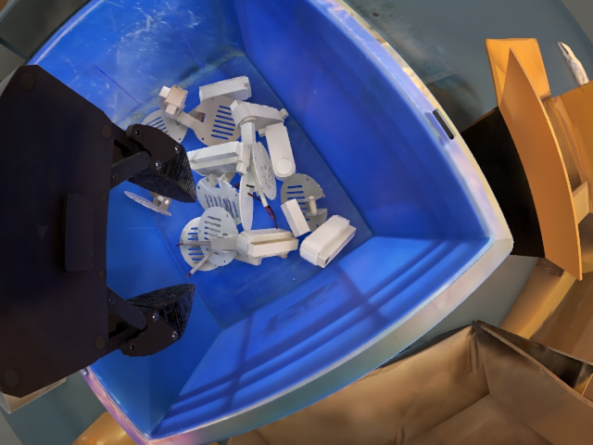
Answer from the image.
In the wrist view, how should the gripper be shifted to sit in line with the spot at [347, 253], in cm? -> right by 14.5 centimetres / down by 1.1 centimetres
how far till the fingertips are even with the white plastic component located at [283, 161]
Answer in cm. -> 10.5 centimetres
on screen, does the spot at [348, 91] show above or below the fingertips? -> above
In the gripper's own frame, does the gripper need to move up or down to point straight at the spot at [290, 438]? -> down
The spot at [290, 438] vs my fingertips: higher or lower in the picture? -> lower
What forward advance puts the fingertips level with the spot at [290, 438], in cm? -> 15.9 centimetres
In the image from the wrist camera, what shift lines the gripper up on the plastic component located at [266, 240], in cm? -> right by 4.6 centimetres / up by 0.5 centimetres
